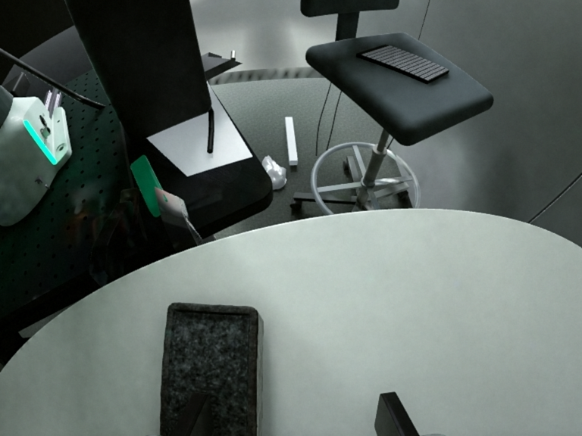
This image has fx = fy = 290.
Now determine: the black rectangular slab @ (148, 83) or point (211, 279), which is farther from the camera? The black rectangular slab @ (148, 83) lies farther out.
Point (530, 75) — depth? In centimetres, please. 54.2 centimetres or so.
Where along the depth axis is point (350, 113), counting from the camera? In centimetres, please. It's 184.9 centimetres away.
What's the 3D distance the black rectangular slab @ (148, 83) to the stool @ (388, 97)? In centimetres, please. 53.0 centimetres
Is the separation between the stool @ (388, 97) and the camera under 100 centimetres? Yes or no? yes
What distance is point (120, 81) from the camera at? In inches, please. Estimated at 9.5 inches.
